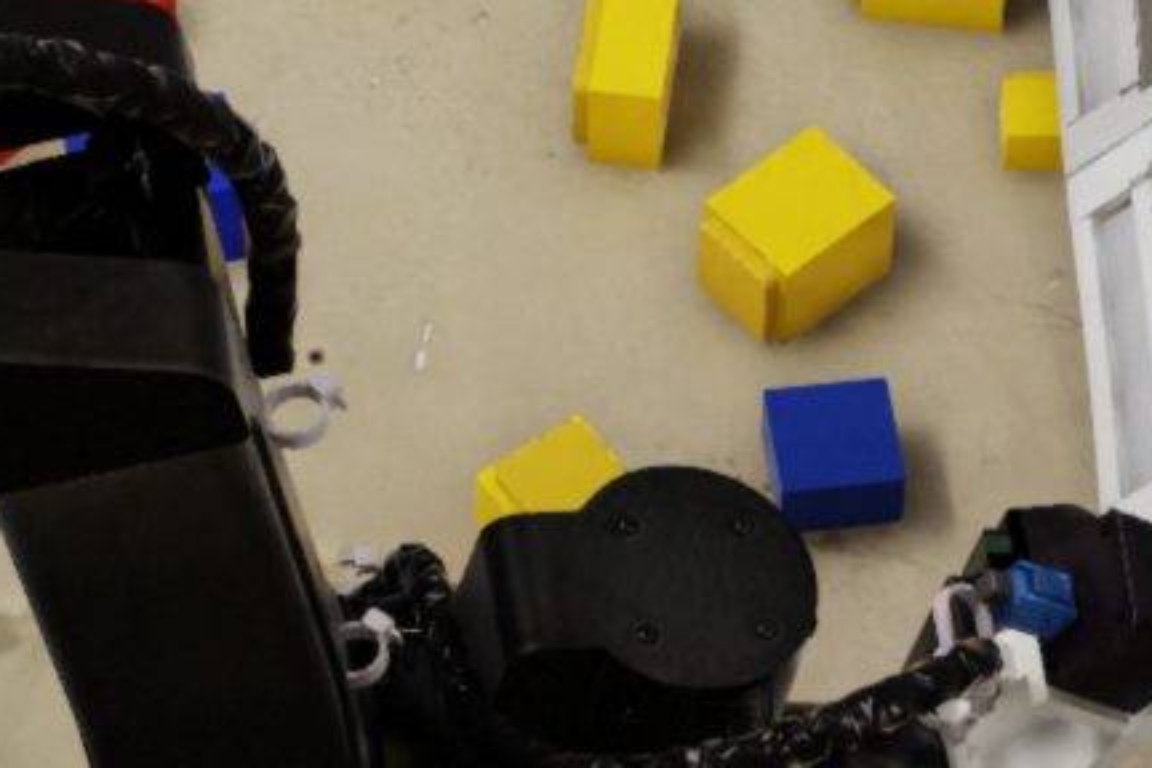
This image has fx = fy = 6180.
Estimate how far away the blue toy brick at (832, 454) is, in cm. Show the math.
True span ~ 3.7 cm
Opposite edges: (823, 384), (843, 527)
Span in the image = sqrt((843 - 823)**2 + (527 - 384)**2) = 144 px
Depth = focal length * true span / span in the image = 6180 * 3.7 / 144 = 158.8 cm
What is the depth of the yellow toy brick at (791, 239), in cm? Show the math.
True span ~ 5.3 cm
Opposite edges: (712, 297), (874, 180)
Span in the image = sqrt((874 - 712)**2 + (297 - 180)**2) = 200 px
Depth = focal length * true span / span in the image = 6180 * 5.3 / 200 = 163.8 cm
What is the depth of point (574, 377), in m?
1.614
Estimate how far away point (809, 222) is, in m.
1.608
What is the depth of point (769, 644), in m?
1.298
